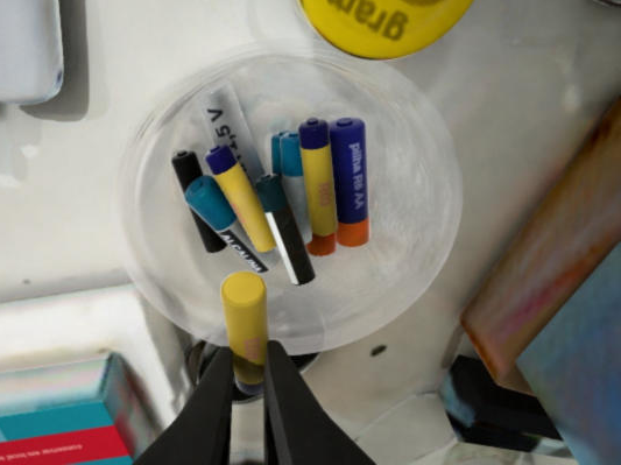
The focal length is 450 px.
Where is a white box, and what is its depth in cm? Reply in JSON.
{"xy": [103, 330], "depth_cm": 17.5}
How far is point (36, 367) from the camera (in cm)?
17.9
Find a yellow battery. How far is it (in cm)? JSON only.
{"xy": [241, 314], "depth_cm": 9.2}
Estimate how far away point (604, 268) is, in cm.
14.3
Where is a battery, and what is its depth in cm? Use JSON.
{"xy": [355, 201], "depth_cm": 15.6}
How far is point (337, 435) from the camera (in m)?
0.068
